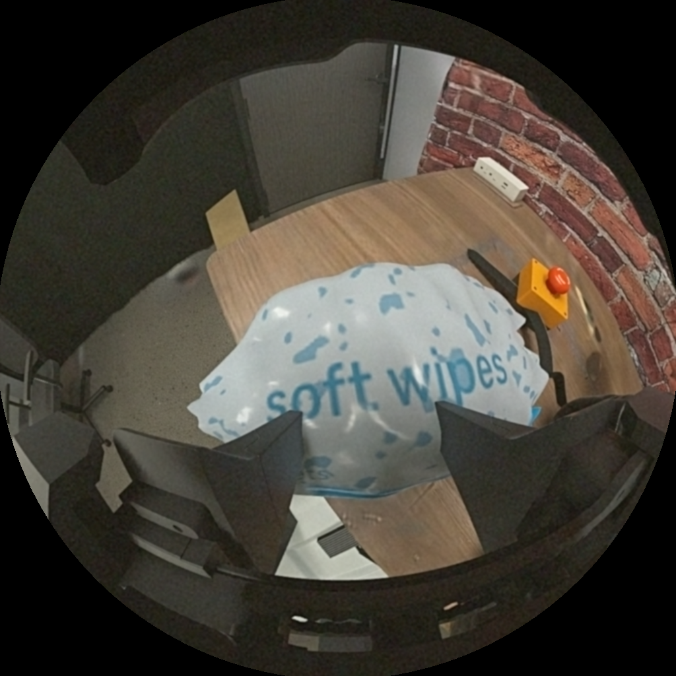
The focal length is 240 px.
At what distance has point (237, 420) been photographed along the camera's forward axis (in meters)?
0.10

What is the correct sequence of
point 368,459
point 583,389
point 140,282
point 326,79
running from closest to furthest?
point 368,459, point 583,389, point 326,79, point 140,282

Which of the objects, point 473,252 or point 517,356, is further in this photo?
point 473,252

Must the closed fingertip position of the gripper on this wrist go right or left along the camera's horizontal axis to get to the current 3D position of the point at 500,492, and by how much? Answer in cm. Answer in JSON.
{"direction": "right", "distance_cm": 3.4}

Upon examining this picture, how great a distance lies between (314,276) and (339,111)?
1549mm

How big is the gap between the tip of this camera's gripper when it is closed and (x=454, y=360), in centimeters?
5.0

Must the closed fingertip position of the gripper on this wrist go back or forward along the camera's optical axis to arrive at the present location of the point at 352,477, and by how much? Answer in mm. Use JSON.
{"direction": "back", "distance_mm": 17}

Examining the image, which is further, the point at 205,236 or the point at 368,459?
the point at 205,236

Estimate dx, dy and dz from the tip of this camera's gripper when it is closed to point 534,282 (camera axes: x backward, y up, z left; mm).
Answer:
(-125, 109, -246)

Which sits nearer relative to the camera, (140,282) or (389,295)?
(389,295)

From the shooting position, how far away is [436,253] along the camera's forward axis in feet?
1.05

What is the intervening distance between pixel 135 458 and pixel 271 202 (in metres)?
1.78

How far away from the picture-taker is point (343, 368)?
10.7cm

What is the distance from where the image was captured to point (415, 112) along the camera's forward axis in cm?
100.7

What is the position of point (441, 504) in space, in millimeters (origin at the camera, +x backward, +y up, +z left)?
(-199, -186, -116)

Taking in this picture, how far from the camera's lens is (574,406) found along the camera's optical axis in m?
0.15

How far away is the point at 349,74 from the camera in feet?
2.54

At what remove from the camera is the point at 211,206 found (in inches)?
46.29

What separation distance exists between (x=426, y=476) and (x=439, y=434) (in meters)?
0.02

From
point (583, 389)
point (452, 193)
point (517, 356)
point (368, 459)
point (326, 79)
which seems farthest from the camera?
point (326, 79)

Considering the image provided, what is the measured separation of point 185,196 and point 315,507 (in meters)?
1.62

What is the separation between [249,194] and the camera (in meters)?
1.27

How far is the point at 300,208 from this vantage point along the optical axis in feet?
5.08

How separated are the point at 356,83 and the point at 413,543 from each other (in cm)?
193.3

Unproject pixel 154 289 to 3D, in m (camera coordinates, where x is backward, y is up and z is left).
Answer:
(-1.309, 0.349, 1.321)

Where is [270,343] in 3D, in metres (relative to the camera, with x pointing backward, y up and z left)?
(-0.125, -0.003, 0.037)

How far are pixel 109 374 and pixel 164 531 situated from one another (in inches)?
74.19
